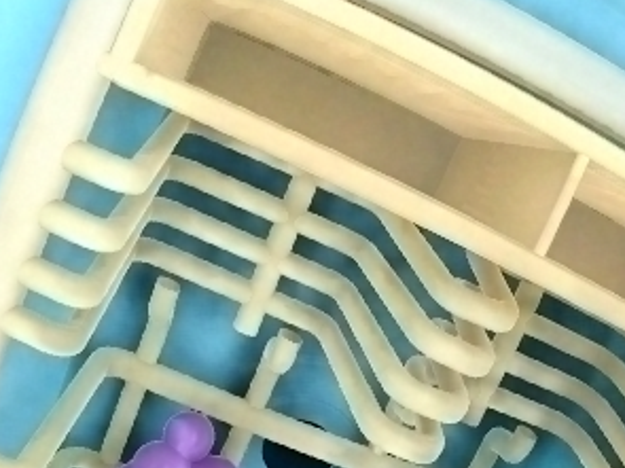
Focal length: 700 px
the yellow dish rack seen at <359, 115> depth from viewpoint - 120 millimeters.
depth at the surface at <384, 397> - 150 millimeters.
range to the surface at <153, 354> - 137 millimeters.
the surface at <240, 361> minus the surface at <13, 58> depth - 66 millimeters.
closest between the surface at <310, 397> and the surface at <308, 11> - The surface at <308, 11>.
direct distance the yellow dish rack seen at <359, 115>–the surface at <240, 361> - 59 millimeters.
